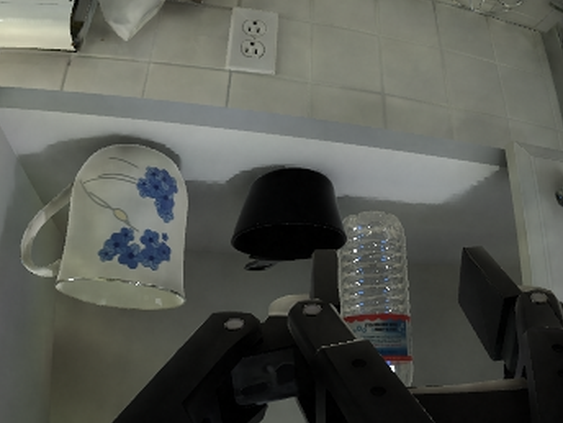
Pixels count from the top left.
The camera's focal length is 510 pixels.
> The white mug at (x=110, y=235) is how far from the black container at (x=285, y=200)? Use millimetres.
122
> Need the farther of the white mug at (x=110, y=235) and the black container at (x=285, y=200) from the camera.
black container
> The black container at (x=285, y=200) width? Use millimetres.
78
